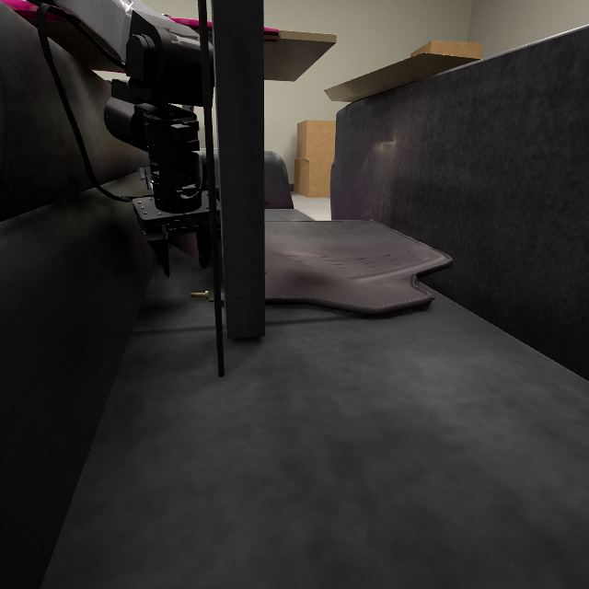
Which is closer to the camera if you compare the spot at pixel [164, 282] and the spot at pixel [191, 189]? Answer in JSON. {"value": "spot at pixel [191, 189]"}
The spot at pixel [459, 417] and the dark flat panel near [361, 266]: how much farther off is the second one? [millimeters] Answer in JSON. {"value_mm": 389}
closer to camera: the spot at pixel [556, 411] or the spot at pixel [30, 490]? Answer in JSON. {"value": "spot at pixel [30, 490]"}
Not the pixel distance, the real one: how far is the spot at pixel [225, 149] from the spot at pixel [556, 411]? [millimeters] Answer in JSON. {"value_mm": 368}
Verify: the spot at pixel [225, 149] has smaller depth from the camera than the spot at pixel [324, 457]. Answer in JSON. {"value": false}
